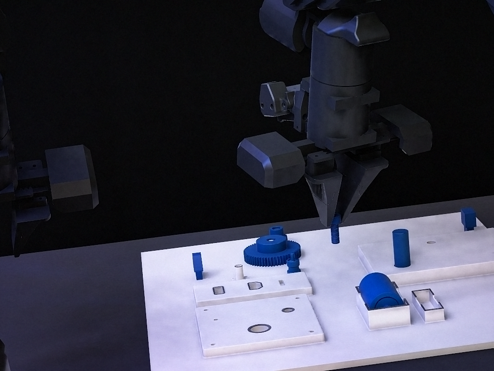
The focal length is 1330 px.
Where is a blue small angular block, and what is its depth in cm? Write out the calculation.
Pixel: (196, 267)
Edge pixels: (196, 252), (199, 279)
Size in pixels = sqrt((199 - 196)**2 + (279 - 252)**2) = 27 px
Physical size ~ 2.9 cm
Depth = focal length * physical size / size in pixels = 1330 * 2.9 / 27 = 142.9 cm
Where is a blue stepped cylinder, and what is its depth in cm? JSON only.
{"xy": [295, 268], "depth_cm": 138.8}
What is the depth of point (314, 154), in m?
1.225
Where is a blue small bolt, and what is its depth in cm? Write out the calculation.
Pixel: (333, 229)
Edge pixels: (334, 243), (336, 213)
Size in pixels = sqrt((336 - 334)**2 + (243 - 213)**2) = 30 px
Physical size ~ 3.0 cm
Depth = focal length * physical size / size in pixels = 1330 * 3.0 / 30 = 133.0 cm
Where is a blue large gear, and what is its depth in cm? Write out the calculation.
Pixel: (261, 256)
Edge pixels: (243, 252), (300, 249)
Size in pixels = sqrt((300 - 243)**2 + (252 - 249)**2) = 57 px
Physical size ~ 6.2 cm
Depth = focal length * physical size / size in pixels = 1330 * 6.2 / 57 = 144.7 cm
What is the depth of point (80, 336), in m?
1.300
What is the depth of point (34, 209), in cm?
114.4
